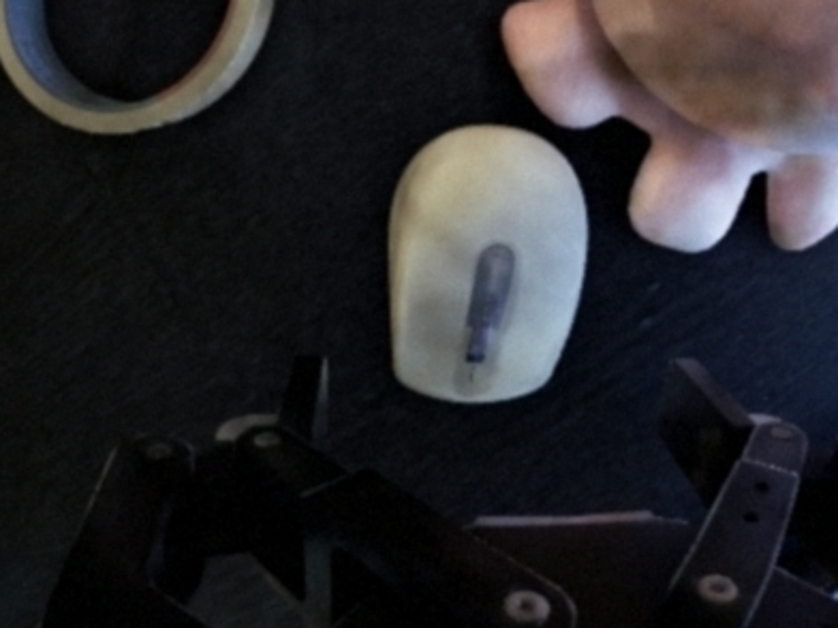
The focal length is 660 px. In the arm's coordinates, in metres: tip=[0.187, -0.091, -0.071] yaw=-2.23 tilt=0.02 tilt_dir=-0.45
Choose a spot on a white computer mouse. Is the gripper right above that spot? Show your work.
White computer mouse: at (462, 289)
Spot straight below the gripper: (480, 335)
Error right in the image ~ -0.007 m
Error up in the image ~ 0.014 m
Image right, in the arm's axes = (cos(yaw), sin(yaw)) = (cos(-2.23), sin(-2.23)) = (-0.612, -0.790)
Image up, in the arm's axes = (-sin(yaw), cos(yaw)) = (0.790, -0.612)
Move = error right * image right + error up * image up = -0.007 * (-0.612, -0.790) + 0.014 * (0.790, -0.612) = (0.015, -0.003) m
Target = tip + move = (0.187, -0.091) + (0.015, -0.003) = (0.202, -0.094) m
Length of the move = sqrt(0.015**2 + (-0.003)**2) = 0.015 m
Lined up (within 0.02 m)? 0.015 < 0.02, so yes
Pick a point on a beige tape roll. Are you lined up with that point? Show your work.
Beige tape roll: at (16, 7)
Spot straight below the gripper: (480, 335)
Error right in the image ~ -0.151 m
Error up in the image ~ 0.102 m
Image right, in the arm's axes = (cos(yaw), sin(yaw)) = (cos(-2.23), sin(-2.23)) = (-0.612, -0.790)
Image up, in the arm's axes = (-sin(yaw), cos(yaw)) = (0.790, -0.612)
Move = error right * image right + error up * image up = -0.151 * (-0.612, -0.790) + 0.102 * (0.790, -0.612) = (0.173, 0.057) m
Target = tip + move = (0.187, -0.091) + (0.173, 0.057) = (0.360, -0.034) m
Length of the move = sqrt(0.173**2 + 0.057**2) = 0.182 m
Lined up (within 0.02 m)? 0.182 >= 0.02, so no
